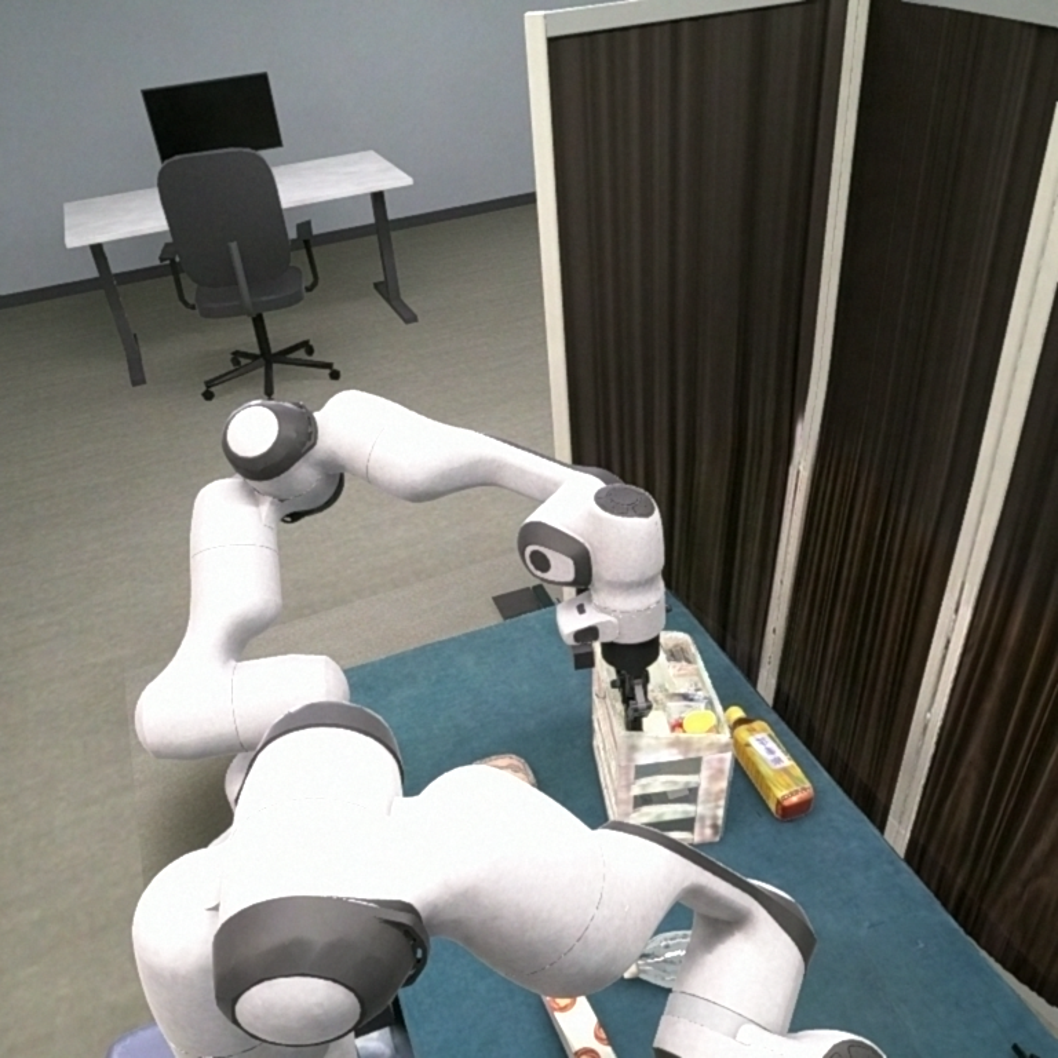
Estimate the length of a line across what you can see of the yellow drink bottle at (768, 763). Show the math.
Real span ≈ 18.1 cm
Edge pixels: (737, 716), (803, 815)
Span in the image = √((803 − 737)² + (815 − 716)²) = 119 px
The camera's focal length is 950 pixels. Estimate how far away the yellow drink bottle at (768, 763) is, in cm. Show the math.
Distance = focal length × real span / span in the image = 950 × 18.1 / 119 = 144.5 cm
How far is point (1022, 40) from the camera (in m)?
1.112
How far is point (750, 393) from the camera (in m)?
1.767
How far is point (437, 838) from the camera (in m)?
0.570
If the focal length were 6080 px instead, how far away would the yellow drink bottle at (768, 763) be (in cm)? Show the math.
Distance = focal length × real span / span in the image = 6080 × 18.1 / 119 = 924.8 cm
